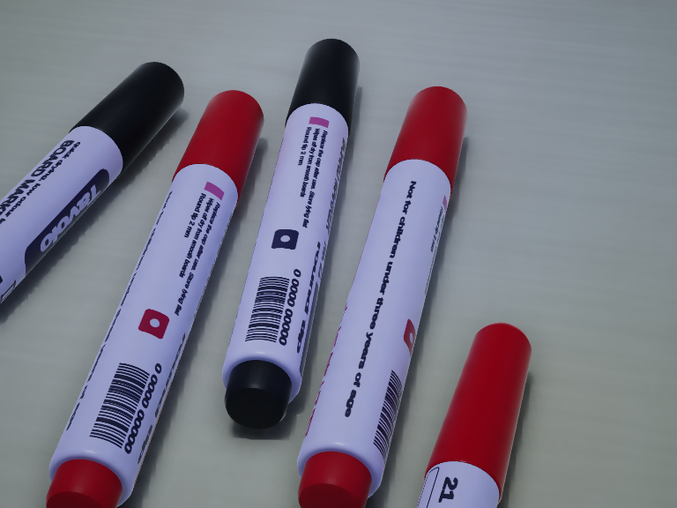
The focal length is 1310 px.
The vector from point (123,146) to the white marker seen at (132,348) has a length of nine centimetres.
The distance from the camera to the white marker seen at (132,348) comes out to twenty-seven centimetres.
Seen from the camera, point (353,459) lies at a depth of twenty-five centimetres.
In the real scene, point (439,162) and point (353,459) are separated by ten centimetres, point to point.
